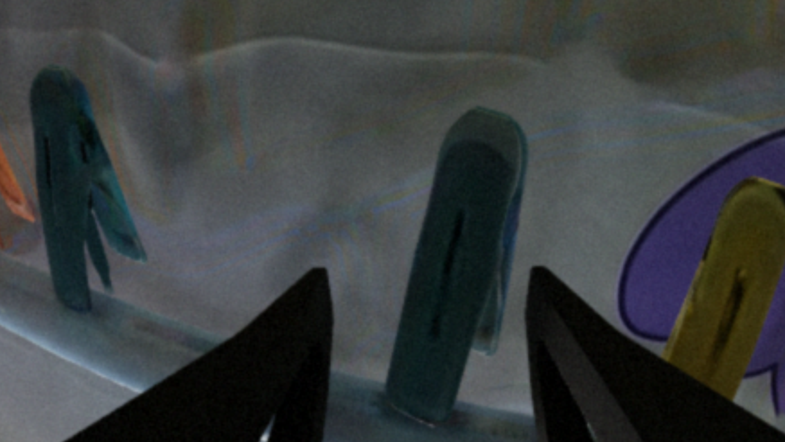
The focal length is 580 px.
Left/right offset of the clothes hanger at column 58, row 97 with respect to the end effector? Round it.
left by 0.08 meters
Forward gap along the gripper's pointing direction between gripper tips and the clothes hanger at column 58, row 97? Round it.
0.02 meters
